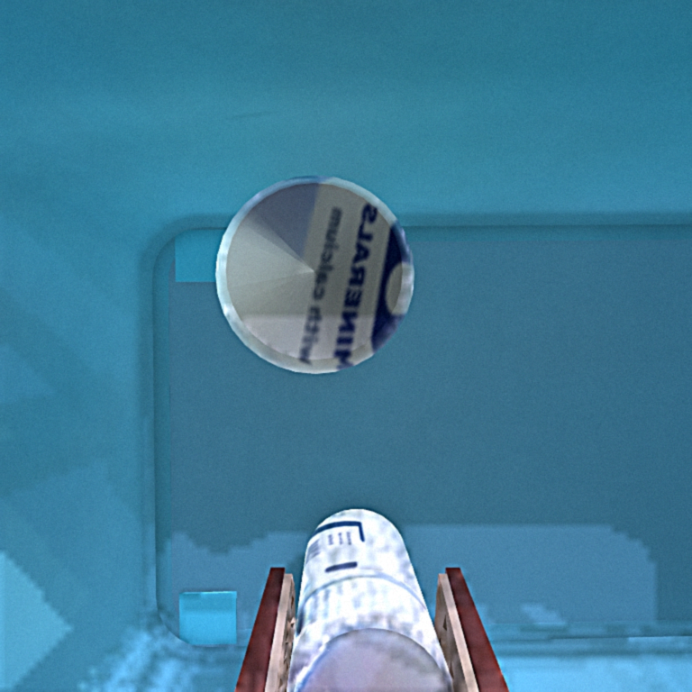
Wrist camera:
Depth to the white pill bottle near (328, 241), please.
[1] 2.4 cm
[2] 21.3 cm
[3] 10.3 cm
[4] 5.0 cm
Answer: 3
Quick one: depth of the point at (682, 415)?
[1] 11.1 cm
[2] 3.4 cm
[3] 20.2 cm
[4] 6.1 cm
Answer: 3
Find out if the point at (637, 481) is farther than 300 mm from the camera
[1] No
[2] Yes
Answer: 1
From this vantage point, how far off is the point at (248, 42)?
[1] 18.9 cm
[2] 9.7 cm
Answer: 2
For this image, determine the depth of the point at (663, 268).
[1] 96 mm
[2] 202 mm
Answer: 2
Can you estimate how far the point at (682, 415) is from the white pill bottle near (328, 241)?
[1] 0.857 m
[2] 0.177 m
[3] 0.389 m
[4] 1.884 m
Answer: 2
